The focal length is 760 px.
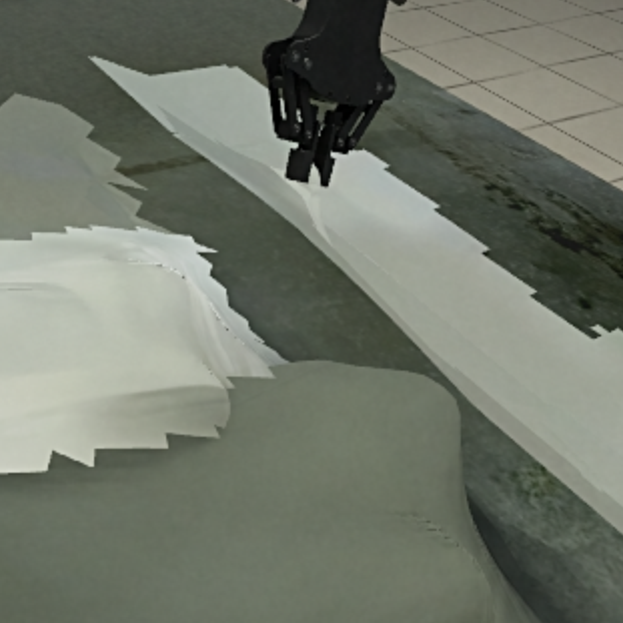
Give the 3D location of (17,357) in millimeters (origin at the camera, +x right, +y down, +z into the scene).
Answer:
(-155, 24, 386)

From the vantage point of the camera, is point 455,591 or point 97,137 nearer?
point 455,591

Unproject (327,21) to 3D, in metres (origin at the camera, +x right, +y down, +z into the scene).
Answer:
(0.008, -0.168, 0.444)

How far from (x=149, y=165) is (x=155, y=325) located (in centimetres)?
33.6

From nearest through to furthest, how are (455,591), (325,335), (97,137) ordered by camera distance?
(455,591) → (325,335) → (97,137)

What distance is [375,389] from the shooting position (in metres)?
0.426

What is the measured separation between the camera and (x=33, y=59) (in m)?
0.913

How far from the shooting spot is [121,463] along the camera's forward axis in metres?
0.385

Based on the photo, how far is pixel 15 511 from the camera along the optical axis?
32.3 cm

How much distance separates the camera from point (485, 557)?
15.77 inches

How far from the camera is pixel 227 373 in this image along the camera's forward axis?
473mm

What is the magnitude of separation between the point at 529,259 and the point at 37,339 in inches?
17.50

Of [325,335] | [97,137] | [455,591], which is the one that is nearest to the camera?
[455,591]

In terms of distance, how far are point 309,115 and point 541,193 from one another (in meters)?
0.388

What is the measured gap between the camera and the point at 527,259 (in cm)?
68.4

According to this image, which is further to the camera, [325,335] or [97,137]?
[97,137]

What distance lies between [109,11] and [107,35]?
0.310 feet

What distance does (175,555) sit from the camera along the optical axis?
30.5 centimetres

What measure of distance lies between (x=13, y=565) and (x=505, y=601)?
0.778ft

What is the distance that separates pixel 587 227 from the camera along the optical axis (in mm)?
736

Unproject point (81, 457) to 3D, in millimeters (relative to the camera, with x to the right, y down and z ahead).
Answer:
(-111, 70, 357)

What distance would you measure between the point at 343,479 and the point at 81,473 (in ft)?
0.429
